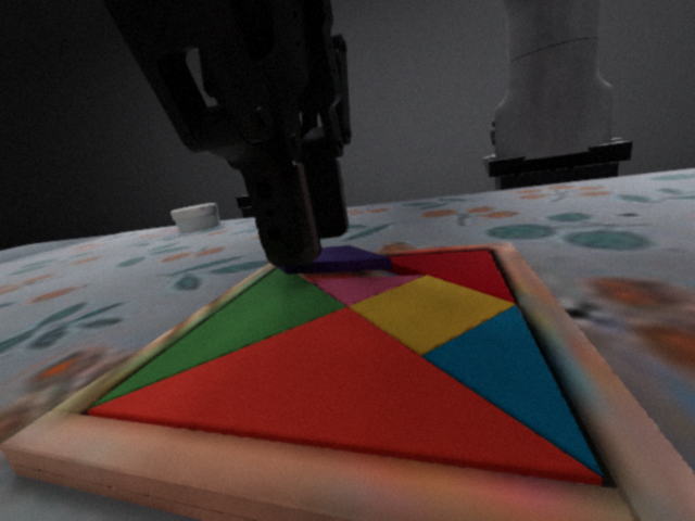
Camera-to-pale round jar at pixel <209, 212> range? 393 millimeters
How far is pixel <521, 439> from where the picture was taken? 45 millimeters
What depth would a depth sensor at the camera report for pixel <515, 96>? 447 millimeters
How far from the camera would you say pixel <500, 122> is? 475 millimeters
Which is farther out, pixel <306, 94> or pixel <122, 21>? Pixel <306, 94>
What's the depth of pixel <213, 131> in this frame? 84 millimeters
How far are pixel <213, 131> and the pale round jar at pixel <209, 212> from each other? 342 millimeters
For this image, determine the depth of pixel <566, 459>. 42 millimeters
